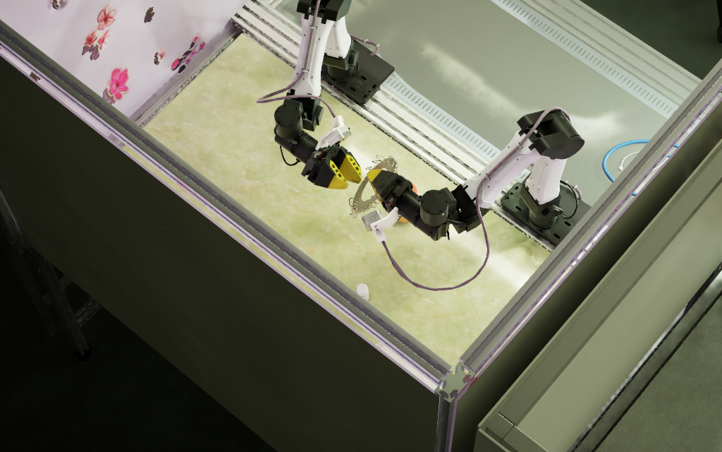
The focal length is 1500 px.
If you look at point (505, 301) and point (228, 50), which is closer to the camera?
point (505, 301)

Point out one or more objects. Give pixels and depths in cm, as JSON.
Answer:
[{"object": "grey ring", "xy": [359, 205], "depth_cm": 324.2}]

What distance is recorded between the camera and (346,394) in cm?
251.2

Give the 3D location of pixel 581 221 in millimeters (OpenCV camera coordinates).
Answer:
(340, -7, 2319)

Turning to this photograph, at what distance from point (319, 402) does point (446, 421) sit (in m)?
0.467

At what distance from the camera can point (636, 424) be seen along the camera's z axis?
3.220 m

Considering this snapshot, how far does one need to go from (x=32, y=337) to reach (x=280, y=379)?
63.68 inches

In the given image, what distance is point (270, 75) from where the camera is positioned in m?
3.634

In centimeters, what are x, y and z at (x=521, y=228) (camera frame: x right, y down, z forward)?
(36.7, 0.6, 344.3)

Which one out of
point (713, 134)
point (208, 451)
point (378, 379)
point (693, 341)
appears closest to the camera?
point (378, 379)

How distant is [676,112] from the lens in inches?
94.75

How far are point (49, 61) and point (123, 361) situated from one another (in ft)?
5.899

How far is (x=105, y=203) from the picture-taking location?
2687mm

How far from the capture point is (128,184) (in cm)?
249.6

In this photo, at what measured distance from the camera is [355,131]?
140.14 inches

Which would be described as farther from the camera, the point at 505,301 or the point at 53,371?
the point at 53,371

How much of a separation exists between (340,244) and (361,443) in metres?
0.817

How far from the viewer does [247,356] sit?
2.792m
